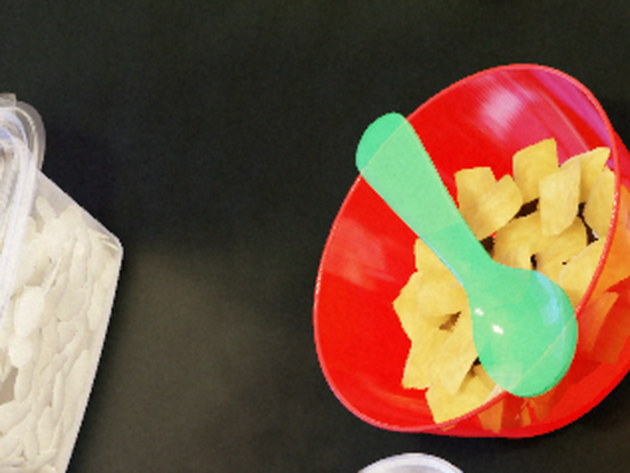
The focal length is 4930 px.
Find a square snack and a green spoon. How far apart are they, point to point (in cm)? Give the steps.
Square snack: pixel (557, 211), depth: about 152.4 cm
Green spoon: pixel (543, 332), depth: about 146.5 cm
Gap across the image: about 3.4 cm
Depth gap = 152.4 - 146.5 = 5.9 cm
Straight-line distance = sqrt(gap across the image^2 + depth gap^2) = sqrt(3.4^2 + 5.9^2) = 6.8 cm
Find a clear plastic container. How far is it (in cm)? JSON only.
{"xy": [66, 334], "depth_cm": 166.6}
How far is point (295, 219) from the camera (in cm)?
164.7
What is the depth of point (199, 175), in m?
1.69
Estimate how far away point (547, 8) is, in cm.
161.0
